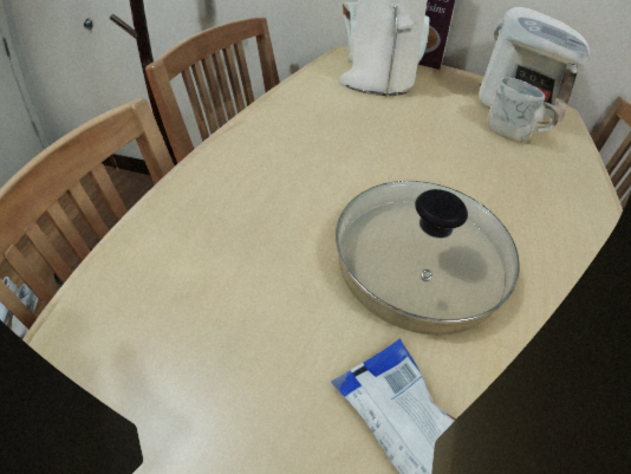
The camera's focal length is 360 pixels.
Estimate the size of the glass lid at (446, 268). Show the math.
Real span ≈ 19.5 cm
Opposite edges: (340, 215), (507, 299)
Apparent span = sqrt((507 - 340)^2 + (299 - 215)^2) = 187 px
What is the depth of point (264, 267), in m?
0.38
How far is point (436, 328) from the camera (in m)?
0.33
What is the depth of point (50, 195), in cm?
35.7
